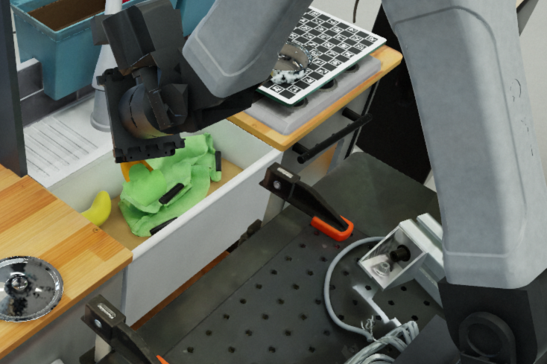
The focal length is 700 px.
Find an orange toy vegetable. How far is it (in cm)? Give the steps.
Position in the image: (136, 179)
Edge pixels: (124, 186), (165, 180)
Span in pixels = √((165 - 124)² + (186 - 180)²) = 41 px
Actual span ≈ 4.7 cm
Depth = focal length × actual span / span in pixels = 700 × 4.7 / 41 = 80.2 cm
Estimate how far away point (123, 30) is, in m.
0.632
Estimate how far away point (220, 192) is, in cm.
97.5
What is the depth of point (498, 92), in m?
0.401
